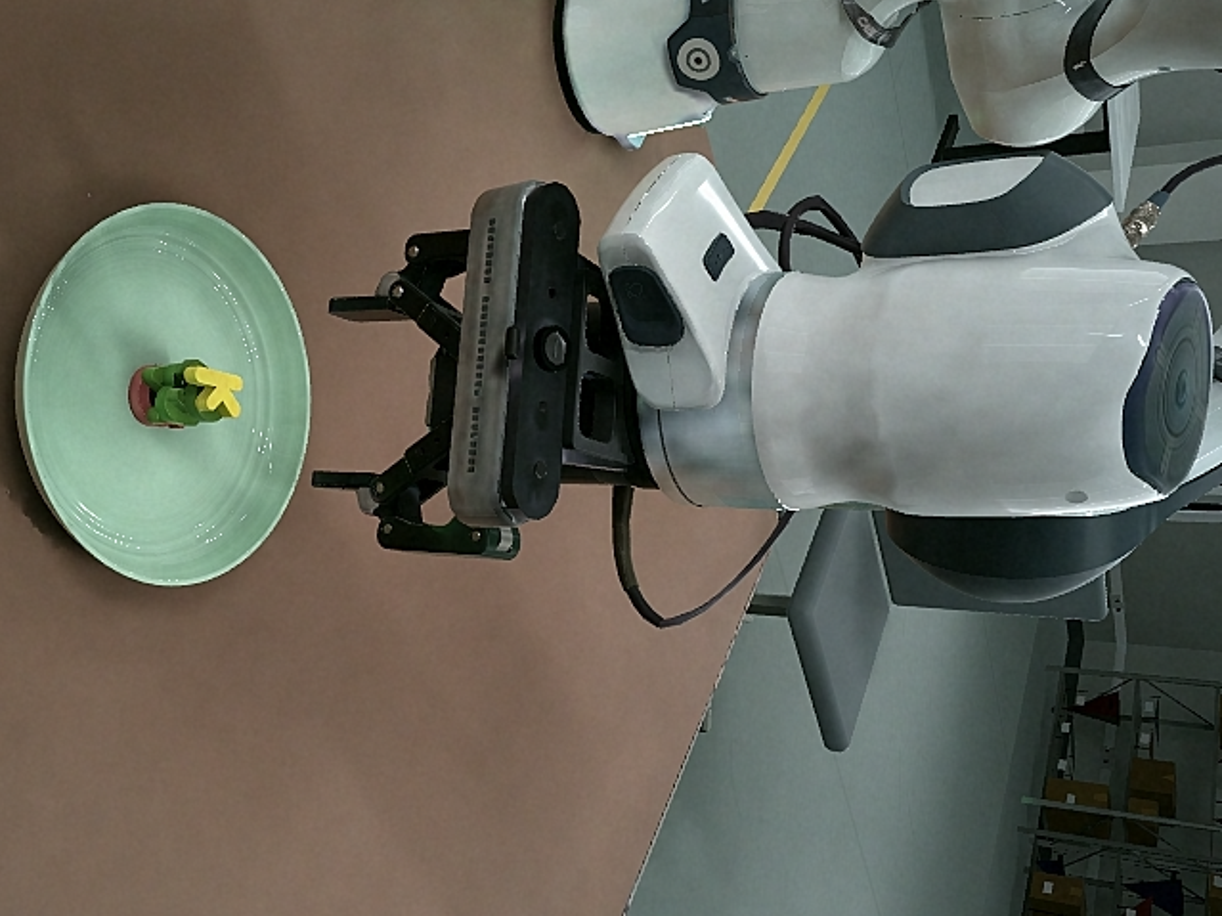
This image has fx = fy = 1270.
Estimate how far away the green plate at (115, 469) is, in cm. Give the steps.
True size ~ 19.8 cm
Opposite edges: (162, 203), (162, 585)
Apparent size = 585 - 203 = 382 px
Depth = focal length * true size / apparent size = 1270 * 19.8 / 382 = 65.8 cm
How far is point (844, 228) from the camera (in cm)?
57.3
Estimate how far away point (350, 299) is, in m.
0.586
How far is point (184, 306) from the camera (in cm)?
69.5
